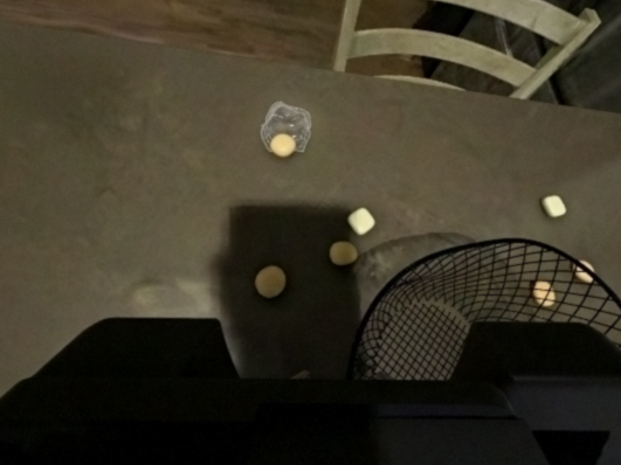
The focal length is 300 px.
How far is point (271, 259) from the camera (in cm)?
25.9
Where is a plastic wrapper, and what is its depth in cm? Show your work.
Location: (288, 125)
Endpoints: (262, 126), (311, 126)
Span in pixels = 311 − 262 = 49 px
Actual span ≈ 4.9 cm
Depth = focal length × actual span ÷ span in pixels = 300 × 4.9 ÷ 49 = 30.0 cm
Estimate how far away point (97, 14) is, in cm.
136.0
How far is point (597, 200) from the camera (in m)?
0.382
